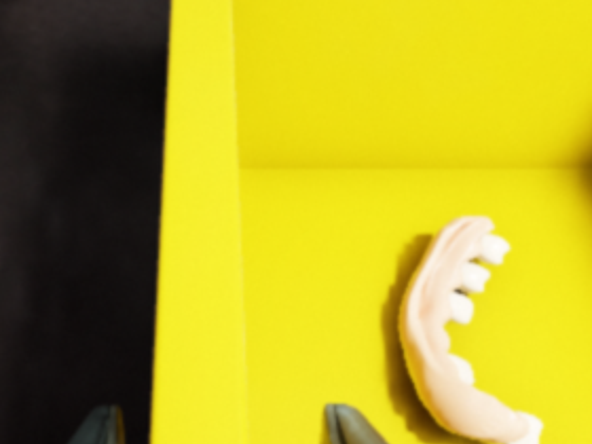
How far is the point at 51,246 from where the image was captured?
0.610 ft

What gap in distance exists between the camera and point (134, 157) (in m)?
0.208

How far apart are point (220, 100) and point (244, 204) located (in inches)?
3.52

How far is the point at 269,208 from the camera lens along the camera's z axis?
0.196 m

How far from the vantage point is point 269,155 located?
201 millimetres

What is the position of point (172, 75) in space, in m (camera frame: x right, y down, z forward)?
(-0.018, -0.022, 0.111)

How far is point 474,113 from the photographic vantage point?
0.196 metres

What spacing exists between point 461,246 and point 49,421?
0.325 ft

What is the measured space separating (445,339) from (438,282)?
0.014 metres

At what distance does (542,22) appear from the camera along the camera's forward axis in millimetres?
177

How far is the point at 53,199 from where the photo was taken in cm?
19.6

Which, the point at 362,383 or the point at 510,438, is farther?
the point at 362,383

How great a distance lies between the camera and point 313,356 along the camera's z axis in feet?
0.556

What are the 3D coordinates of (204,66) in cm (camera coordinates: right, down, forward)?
(-1.4, -2.3, 11.2)
